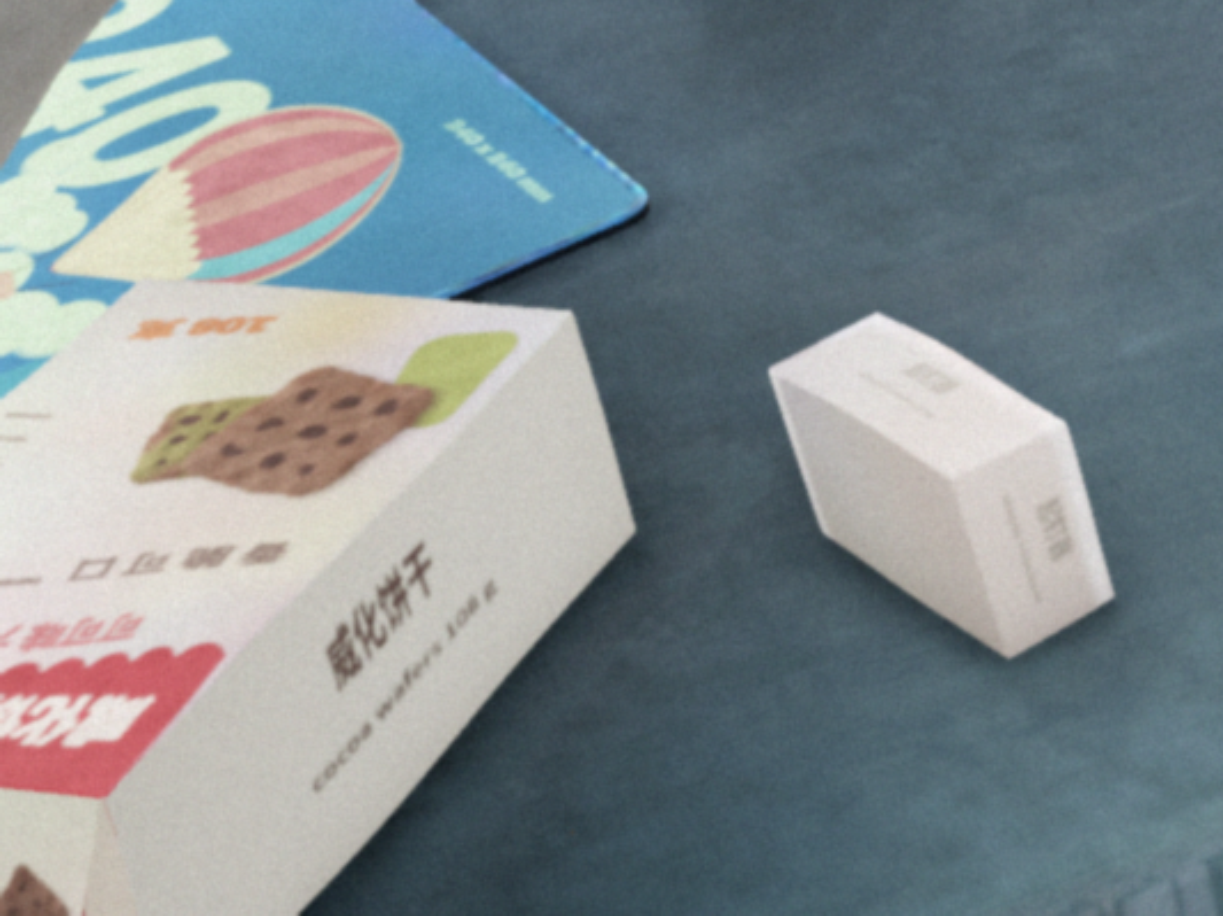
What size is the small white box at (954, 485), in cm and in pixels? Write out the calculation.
Physical span ≈ 7.3 cm
Edges: (773, 365), (1114, 592)
Span in the image = √((1114 - 773)² + (592 - 365)²) = 410 px
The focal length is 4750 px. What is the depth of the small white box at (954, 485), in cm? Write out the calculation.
Distance = focal length × physical span / span in the image = 4750 × 7.3 / 410 = 84.6 cm
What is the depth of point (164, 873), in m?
0.764
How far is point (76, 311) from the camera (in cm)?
99.7
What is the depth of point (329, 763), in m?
0.794
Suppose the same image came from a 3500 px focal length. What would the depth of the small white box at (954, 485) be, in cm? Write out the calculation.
Distance = focal length × physical span / span in the image = 3500 × 7.3 / 410 = 62.3 cm
